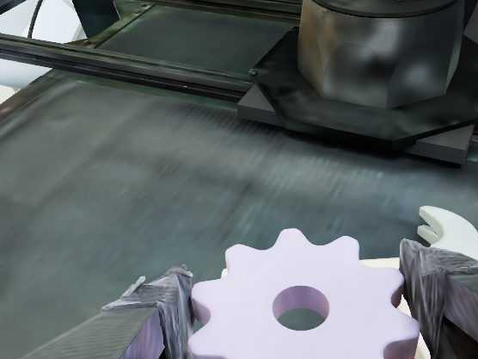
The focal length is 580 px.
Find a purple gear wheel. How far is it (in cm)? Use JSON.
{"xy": [297, 358], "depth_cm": 12.3}
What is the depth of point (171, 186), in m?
0.437
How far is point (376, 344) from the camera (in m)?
0.125
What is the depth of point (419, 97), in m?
0.450
